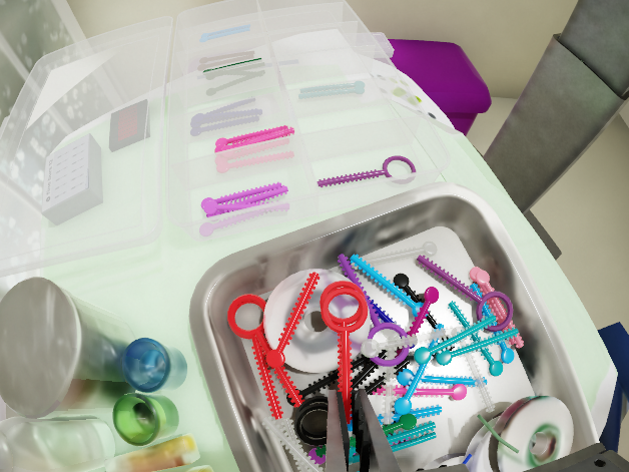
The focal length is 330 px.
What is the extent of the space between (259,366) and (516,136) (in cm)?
59.8

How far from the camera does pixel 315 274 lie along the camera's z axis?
197 mm

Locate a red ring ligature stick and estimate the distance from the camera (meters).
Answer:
(348,413), 0.160 meters

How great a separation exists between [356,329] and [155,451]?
5.55 inches

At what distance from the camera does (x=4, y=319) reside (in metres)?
0.124

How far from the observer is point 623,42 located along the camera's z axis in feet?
0.826

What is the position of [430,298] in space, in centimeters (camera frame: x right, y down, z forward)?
(7.1, 3.8, 19.4)

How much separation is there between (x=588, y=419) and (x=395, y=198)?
20.7 cm

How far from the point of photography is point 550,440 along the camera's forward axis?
130 mm

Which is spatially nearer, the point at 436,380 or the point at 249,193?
the point at 436,380

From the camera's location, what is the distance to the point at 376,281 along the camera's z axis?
0.675 ft

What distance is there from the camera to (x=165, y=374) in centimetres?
15.7

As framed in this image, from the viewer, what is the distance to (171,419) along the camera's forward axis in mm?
163

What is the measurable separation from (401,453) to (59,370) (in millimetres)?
192

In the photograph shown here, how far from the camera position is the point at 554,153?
1.520ft

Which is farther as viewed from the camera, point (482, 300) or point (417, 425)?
point (482, 300)

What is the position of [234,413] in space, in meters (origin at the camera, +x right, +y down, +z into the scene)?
(-0.042, 0.094, 0.156)

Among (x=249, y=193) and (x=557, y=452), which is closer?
(x=557, y=452)

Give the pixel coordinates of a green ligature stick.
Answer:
(407, 420)
